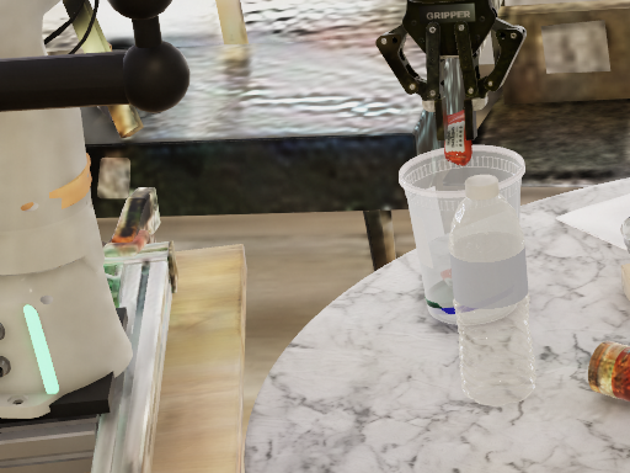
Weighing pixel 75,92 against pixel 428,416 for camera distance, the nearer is pixel 75,92.
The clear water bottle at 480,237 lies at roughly 1.62 meters from the camera.
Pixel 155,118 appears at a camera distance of 3.48 meters.
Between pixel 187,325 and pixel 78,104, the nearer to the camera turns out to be pixel 78,104.
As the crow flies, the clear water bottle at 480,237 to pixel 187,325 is 0.30 meters.
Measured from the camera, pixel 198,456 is 1.55 meters away.
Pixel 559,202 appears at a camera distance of 2.08 meters.
